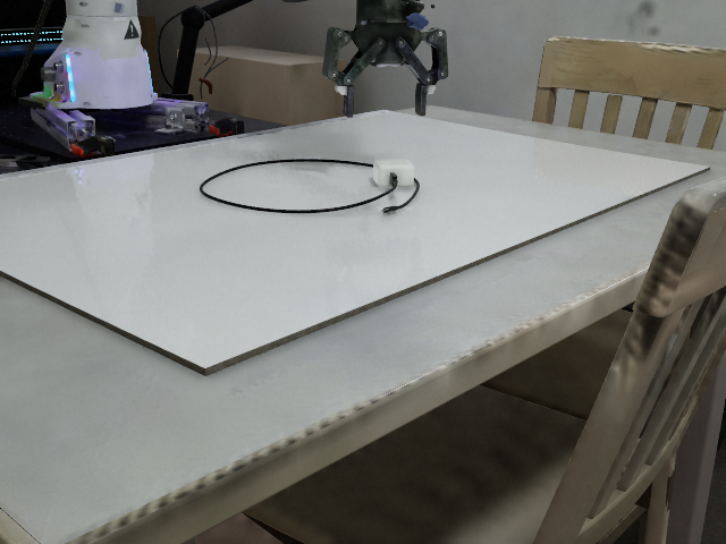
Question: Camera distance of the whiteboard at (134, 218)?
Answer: about 94.1 centimetres

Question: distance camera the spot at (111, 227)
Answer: about 90.8 centimetres

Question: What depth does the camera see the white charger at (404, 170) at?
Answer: about 107.7 centimetres

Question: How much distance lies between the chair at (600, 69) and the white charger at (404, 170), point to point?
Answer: about 69.0 centimetres

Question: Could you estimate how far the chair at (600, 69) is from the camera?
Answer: about 160.0 centimetres

